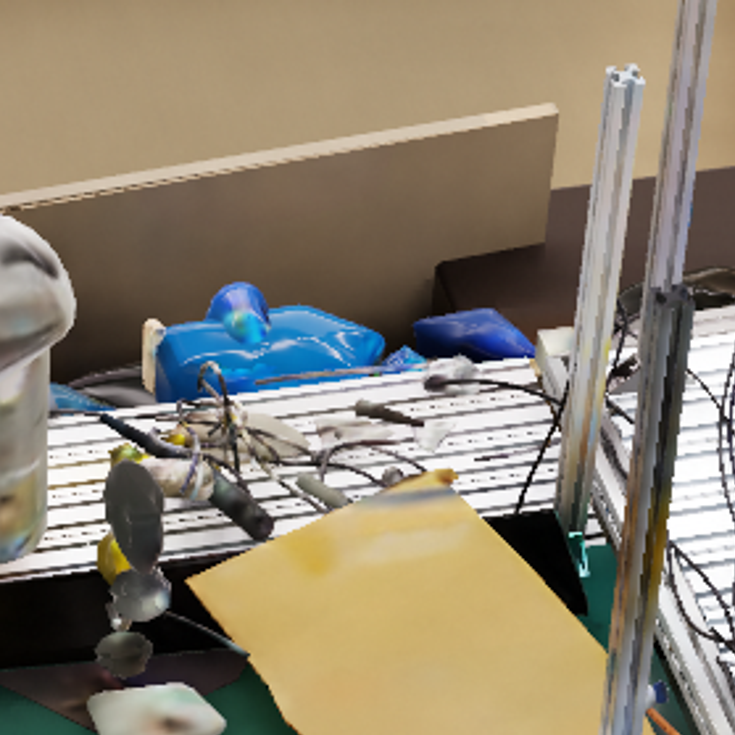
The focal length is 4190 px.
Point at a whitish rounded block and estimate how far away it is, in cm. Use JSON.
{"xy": [172, 723], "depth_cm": 414.9}
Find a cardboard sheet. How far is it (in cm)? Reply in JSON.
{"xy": [372, 628], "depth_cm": 423.1}
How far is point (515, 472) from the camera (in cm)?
447.3
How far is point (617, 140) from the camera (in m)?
3.987
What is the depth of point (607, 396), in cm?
447.8
